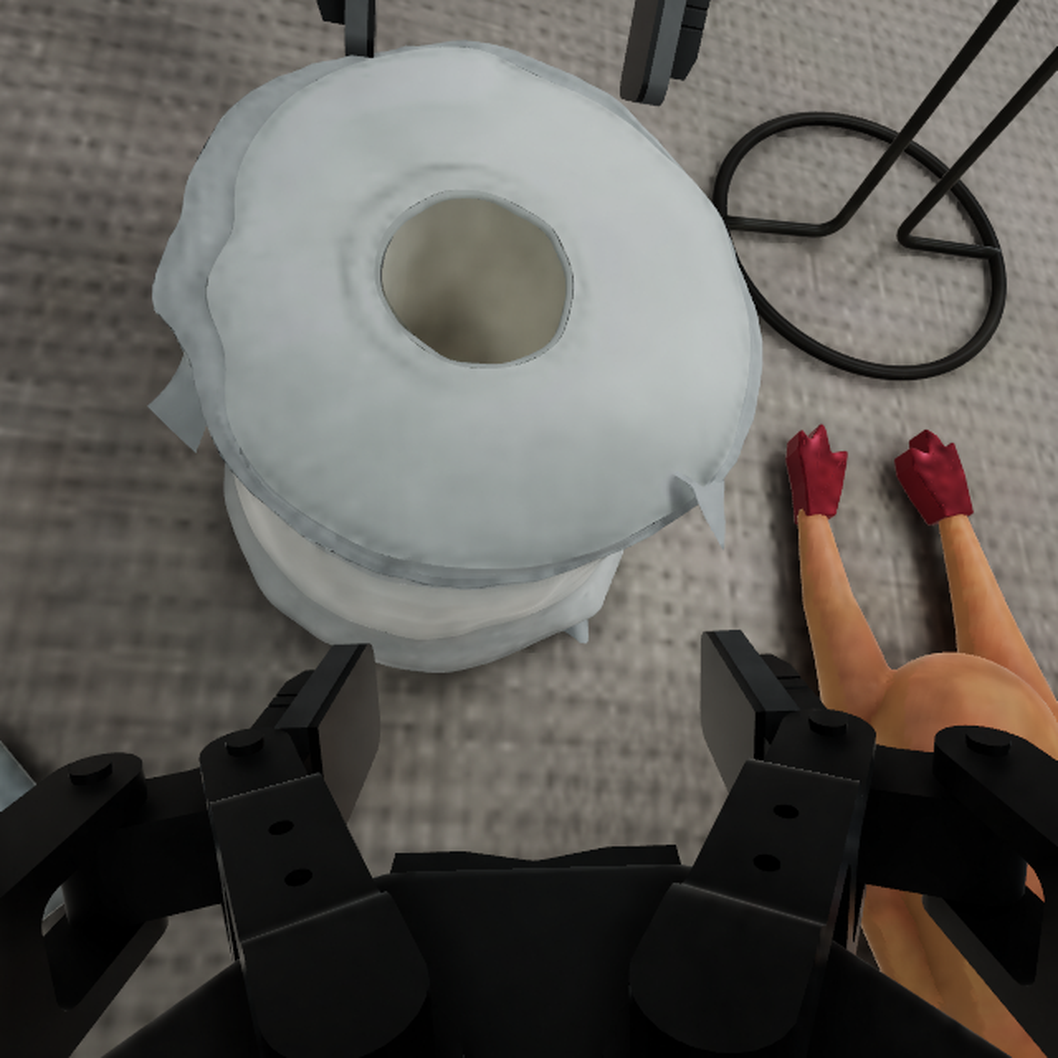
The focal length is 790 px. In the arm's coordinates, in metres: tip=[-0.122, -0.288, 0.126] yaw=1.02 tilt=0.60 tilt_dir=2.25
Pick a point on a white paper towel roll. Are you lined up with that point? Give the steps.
White paper towel roll: pixel (336, 293)
Where the gripper would land if lowered straight down: (481, 726)
Offset right in the image: about -0.041 m
Offset up in the image: about 0.073 m
Image right, in the arm's axes = (cos(yaw), sin(yaw)) = (cos(1.02), sin(1.02)) = (0.523, 0.852)
Image up, in the arm's axes = (-sin(yaw), cos(yaw)) = (-0.852, 0.523)
Move = offset right * image right + offset up * image up = -0.041 * (0.523, 0.852) + 0.073 * (-0.852, 0.523) = (-0.084, 0.003) m
Goal = tip + move = (-0.122, -0.288) + (-0.084, 0.003) = (-0.206, -0.285) m
Distance to move = sqrt((-0.084)^2 + 0.003^2) = 0.084 m
Lined up (within 0.02 m)? 0.084 >= 0.02, so no
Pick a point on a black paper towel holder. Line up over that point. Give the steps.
Black paper towel holder: pixel (739, 149)
Where the gripper would land if lowered straight down: (481, 726)
Offset right in the image: about 0.107 m
Offset up in the image: about 0.225 m
Image right, in the arm's axes = (cos(yaw), sin(yaw)) = (cos(1.02), sin(1.02)) = (0.523, 0.852)
Image up, in the arm's axes = (-sin(yaw), cos(yaw)) = (-0.852, 0.523)
Move = offset right * image right + offset up * image up = 0.107 * (0.523, 0.852) + 0.225 * (-0.852, 0.523) = (-0.136, 0.209) m
Goal = tip + move = (-0.122, -0.288) + (-0.136, 0.209) = (-0.258, -0.079) m
Distance to move = sqrt((-0.136)^2 + 0.209^2) = 0.249 m
Lined up to begin with (within 0.02 m)? 0.249 >= 0.02, so no
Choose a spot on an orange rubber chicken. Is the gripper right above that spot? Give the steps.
Orange rubber chicken: pixel (943, 685)
Where the gripper would land if lowered straight down: (481, 726)
Offset right in the image: about 0.120 m
Offset up in the image: about 0.005 m
Image right, in the arm's axes = (cos(yaw), sin(yaw)) = (cos(1.02), sin(1.02)) = (0.523, 0.852)
Image up, in the arm's axes = (-sin(yaw), cos(yaw)) = (-0.852, 0.523)
Move = offset right * image right + offset up * image up = 0.120 * (0.523, 0.852) + 0.005 * (-0.852, 0.523) = (0.058, 0.105) m
Goal = tip + move = (-0.122, -0.288) + (0.058, 0.105) = (-0.064, -0.183) m
Distance to move = sqrt(0.058^2 + 0.105^2) = 0.120 m
Lined up (within 0.02 m)? 0.120 >= 0.02, so no
